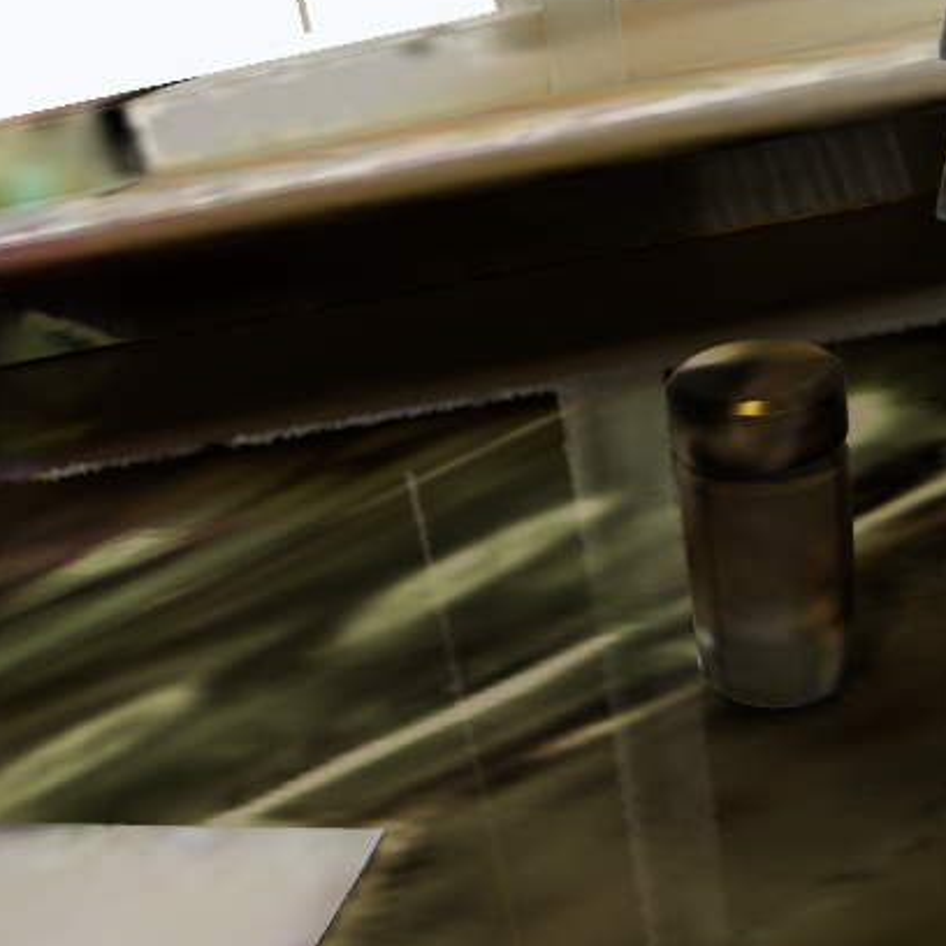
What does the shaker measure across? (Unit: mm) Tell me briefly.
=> The real-world width of the shaker is close to 44 mm.
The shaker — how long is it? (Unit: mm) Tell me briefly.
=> A ruler laid along the shaker would read about 99 mm.
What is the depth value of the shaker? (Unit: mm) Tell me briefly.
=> From the lens, the shaker is about 351 mm away.
